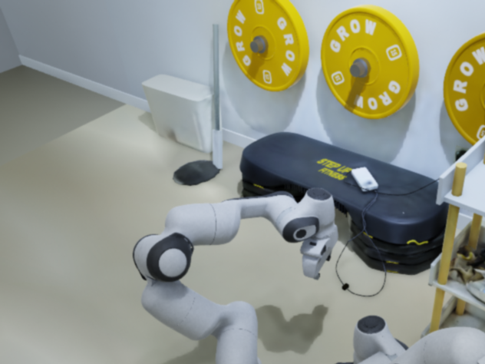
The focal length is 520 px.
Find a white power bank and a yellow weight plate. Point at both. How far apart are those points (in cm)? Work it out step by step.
White power bank: at (364, 180), depth ≈ 212.3 cm
Yellow weight plate: at (364, 28), depth ≈ 195.6 cm
Offset in the image plane ≈ 56.3 cm
Depth offset = 212.3 - 195.6 = 16.7 cm
Total distance = √(offset in the image plane² + depth offset²) = √(56.3² + 16.7²) = 58.7 cm
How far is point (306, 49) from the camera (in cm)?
221.0
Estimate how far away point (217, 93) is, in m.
2.633
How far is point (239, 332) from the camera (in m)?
1.383
